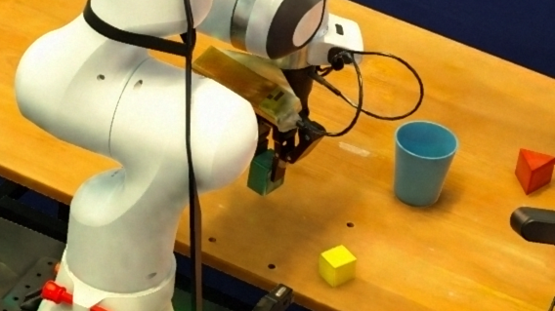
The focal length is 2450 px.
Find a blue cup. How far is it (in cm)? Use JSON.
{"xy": [432, 147], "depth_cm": 301.7}
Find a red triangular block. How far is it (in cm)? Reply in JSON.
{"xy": [541, 171], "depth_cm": 304.2}
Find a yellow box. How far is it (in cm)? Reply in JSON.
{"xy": [343, 265], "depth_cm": 285.2}
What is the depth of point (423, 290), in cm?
287.5
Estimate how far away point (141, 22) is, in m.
2.343
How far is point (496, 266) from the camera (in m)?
2.927
